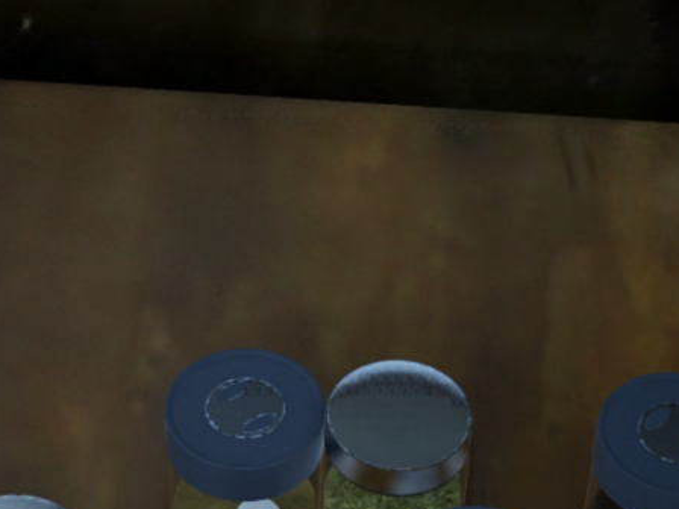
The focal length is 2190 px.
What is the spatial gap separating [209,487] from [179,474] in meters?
0.023

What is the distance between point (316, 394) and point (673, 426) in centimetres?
19.9

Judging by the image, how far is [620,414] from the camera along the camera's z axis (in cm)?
121.4

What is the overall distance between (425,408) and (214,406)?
0.116 meters

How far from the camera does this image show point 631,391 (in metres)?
1.226

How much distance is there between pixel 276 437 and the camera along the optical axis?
3.922 feet

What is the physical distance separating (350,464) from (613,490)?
0.483 ft

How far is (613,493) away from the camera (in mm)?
1201

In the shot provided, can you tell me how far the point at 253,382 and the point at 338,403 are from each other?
2.16 inches

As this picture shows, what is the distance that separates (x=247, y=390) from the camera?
1.218 meters

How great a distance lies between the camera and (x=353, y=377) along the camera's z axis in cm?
121.0

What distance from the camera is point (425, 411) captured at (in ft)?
3.917

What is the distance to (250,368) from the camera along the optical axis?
1.230 m

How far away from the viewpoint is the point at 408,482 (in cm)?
117.2

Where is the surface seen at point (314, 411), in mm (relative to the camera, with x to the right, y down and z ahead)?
(-14, 87, 1209)

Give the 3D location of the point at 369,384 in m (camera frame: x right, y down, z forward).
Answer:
(0.016, 0.071, 1.207)

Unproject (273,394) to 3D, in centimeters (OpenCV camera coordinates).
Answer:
(-3.7, 7.8, 121.6)
